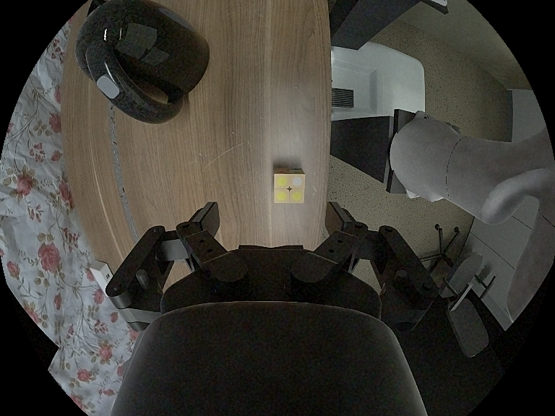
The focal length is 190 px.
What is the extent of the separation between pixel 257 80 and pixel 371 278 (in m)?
1.825

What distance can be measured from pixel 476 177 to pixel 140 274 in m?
0.308

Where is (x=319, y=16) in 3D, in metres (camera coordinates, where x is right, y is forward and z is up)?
(0.077, 0.226, 0.353)

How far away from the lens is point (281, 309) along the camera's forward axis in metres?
0.028

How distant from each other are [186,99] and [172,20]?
0.163m

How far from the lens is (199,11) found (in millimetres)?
214

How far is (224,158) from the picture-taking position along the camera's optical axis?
1.104 feet

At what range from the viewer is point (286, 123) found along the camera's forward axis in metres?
0.313

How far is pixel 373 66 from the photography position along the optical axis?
633 millimetres

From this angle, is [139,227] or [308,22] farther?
[139,227]

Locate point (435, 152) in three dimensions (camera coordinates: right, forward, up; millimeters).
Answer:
(236, 214, 84)

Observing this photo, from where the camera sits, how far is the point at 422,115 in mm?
279

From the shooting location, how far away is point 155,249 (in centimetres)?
8.5

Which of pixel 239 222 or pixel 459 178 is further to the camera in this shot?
pixel 239 222

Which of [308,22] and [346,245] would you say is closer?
[346,245]

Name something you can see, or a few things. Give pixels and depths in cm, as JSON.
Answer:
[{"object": "black kettle", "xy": [131, 57], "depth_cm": 12.3}, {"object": "wooden puzzle cube", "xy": [290, 187], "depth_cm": 30.8}]

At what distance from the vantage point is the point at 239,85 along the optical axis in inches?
11.22

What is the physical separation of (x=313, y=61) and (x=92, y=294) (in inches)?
35.17
